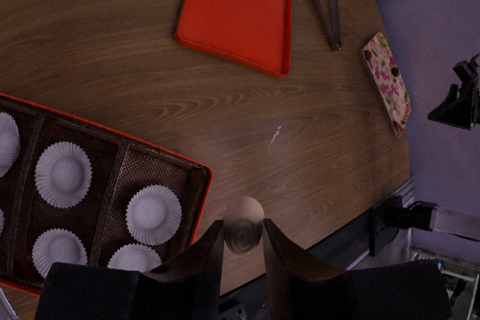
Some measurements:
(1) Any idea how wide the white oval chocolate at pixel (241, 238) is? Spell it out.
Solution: Twenty-two millimetres
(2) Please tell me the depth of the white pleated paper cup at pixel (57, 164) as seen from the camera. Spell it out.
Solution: Two hundred thirty-eight millimetres
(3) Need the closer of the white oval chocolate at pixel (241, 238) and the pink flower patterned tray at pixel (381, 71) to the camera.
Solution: The white oval chocolate
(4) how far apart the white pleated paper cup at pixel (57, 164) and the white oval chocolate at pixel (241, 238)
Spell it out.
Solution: Two hundred forty-eight millimetres
